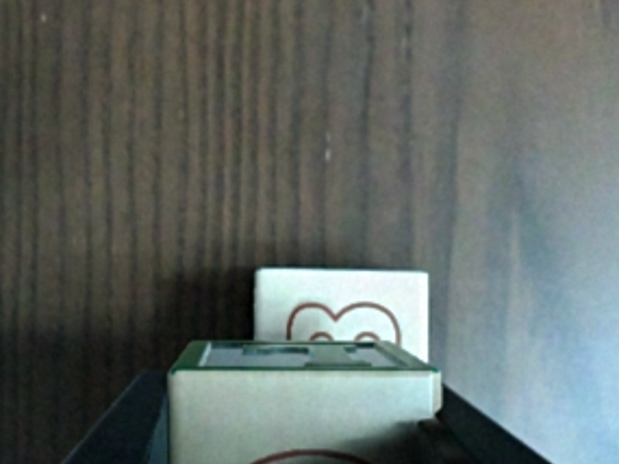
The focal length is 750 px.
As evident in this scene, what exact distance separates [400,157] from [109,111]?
2.48 inches

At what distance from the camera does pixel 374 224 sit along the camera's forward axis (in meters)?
0.16

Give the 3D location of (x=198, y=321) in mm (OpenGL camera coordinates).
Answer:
(-23, -19, -157)

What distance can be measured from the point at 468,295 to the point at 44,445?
0.307 ft

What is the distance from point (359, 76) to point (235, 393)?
0.10 m

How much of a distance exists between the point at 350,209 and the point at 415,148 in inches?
0.74

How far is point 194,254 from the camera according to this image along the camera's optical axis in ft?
0.52

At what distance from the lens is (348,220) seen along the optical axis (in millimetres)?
159

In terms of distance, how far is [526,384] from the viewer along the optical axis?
15.9 cm

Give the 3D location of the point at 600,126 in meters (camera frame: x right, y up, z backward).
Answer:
(0.061, 0.022, -0.162)

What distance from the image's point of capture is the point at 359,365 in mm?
85

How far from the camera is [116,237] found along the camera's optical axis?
157 mm

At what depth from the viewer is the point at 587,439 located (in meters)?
0.16

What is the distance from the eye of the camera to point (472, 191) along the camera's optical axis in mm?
161

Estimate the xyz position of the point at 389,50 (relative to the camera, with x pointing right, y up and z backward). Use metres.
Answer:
(0.017, 0.039, -0.162)

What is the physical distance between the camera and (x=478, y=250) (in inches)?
6.29
